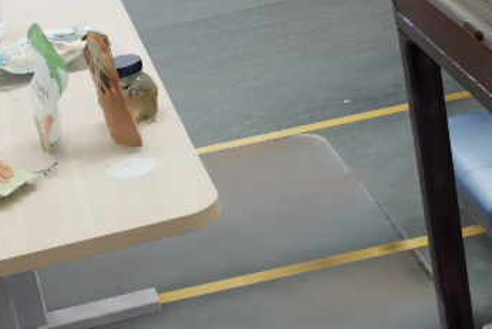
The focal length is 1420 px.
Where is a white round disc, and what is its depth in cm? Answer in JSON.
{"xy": [135, 170], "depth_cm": 203.6}
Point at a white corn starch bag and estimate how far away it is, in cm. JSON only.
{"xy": [50, 77], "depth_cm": 213.2}
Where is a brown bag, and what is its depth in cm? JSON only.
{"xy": [95, 43], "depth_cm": 210.8}
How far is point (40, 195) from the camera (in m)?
2.022
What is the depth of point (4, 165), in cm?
205.9
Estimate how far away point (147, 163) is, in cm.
205.3
